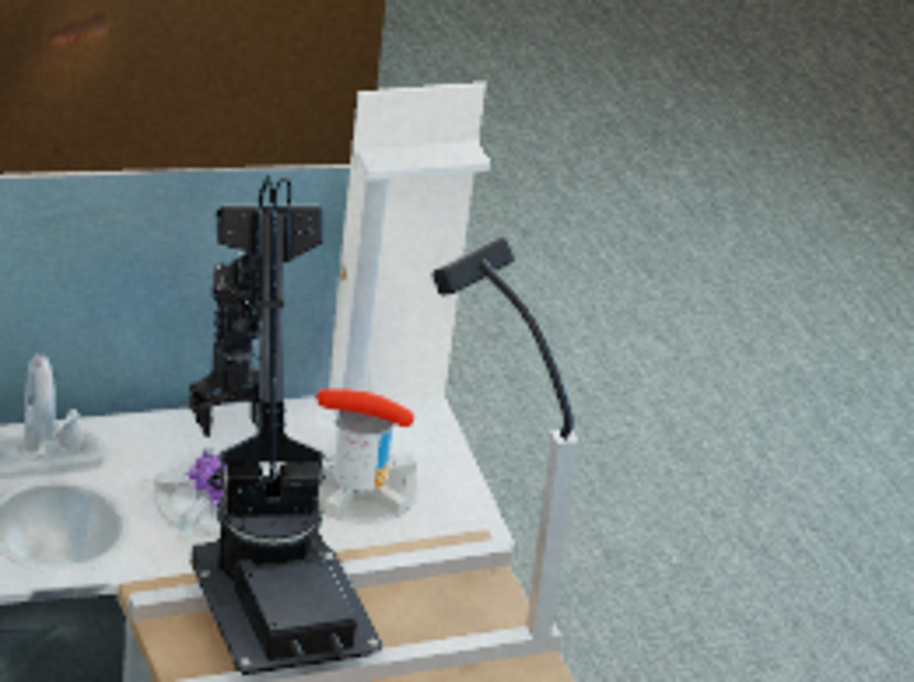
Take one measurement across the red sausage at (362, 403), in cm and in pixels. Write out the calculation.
Physical span: about 11.1 cm
Endpoints: (318, 393), (416, 416)
Span in pixels = sqrt((416 - 318)^2 + (416 - 393)^2) = 101 px
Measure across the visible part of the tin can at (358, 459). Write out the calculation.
Physical span: about 8.2 cm
Endpoints: (355, 488), (364, 416)
Span in pixels = sqrt((364 - 355)^2 + (488 - 416)^2) = 73 px
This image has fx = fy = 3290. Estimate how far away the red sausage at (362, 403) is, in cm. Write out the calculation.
Distance = focal length * physical span / span in pixels = 3290 * 11.1 / 101 = 361.6 cm
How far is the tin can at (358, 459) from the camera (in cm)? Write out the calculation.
Distance = focal length * physical span / span in pixels = 3290 * 8.2 / 73 = 369.6 cm
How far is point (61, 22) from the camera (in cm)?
431.9
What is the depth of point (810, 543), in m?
4.443
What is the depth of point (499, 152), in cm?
516.6
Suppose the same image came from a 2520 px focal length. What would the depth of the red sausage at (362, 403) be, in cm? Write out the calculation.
Distance = focal length * physical span / span in pixels = 2520 * 11.1 / 101 = 277.0 cm
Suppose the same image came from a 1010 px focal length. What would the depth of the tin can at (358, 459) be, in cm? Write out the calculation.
Distance = focal length * physical span / span in pixels = 1010 * 8.2 / 73 = 113.5 cm
